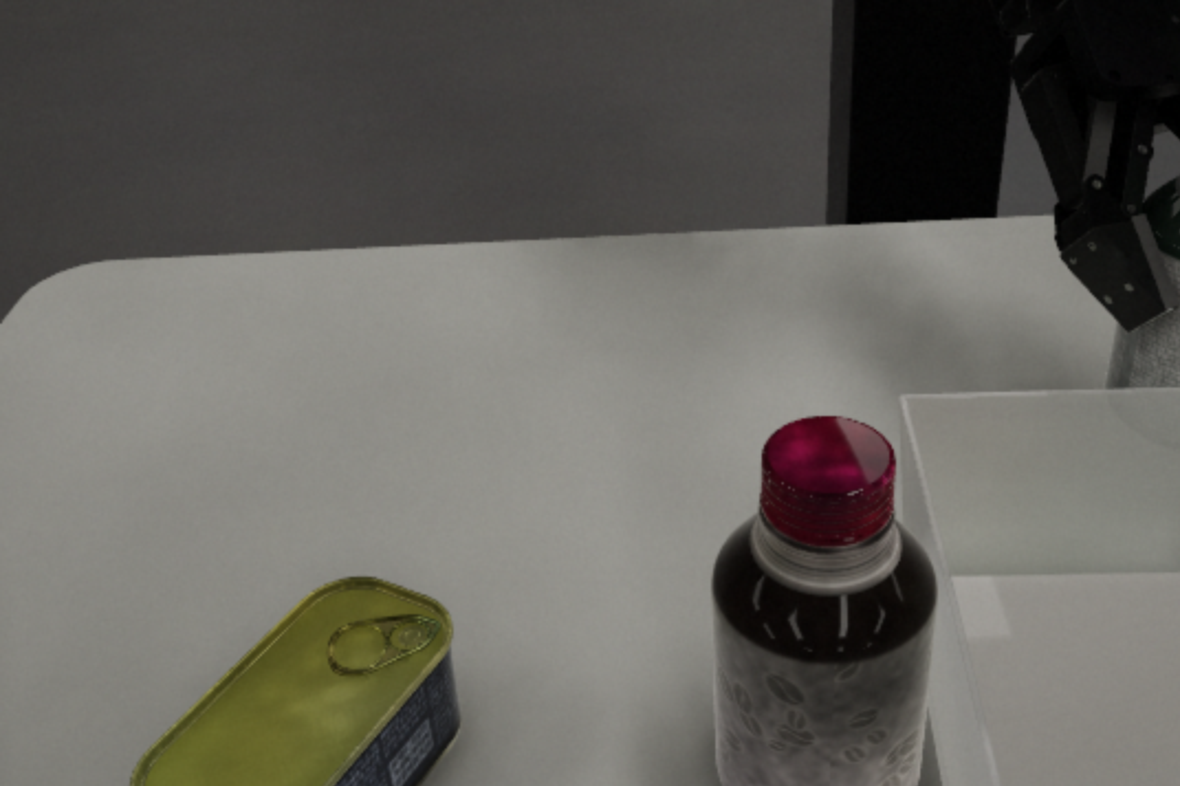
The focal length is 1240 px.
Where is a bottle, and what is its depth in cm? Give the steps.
Pixel: (804, 762)
Opposite edges: (713, 673), (928, 683)
Span in pixels = √((928 - 713)² + (683 - 673)²) = 215 px
Actual span ≈ 6.3 cm
Depth = focal length · actual span / span in pixels = 1240 · 6.3 / 215 = 36.3 cm
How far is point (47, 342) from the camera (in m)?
0.64
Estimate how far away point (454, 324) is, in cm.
64.7
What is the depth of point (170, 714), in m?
0.43
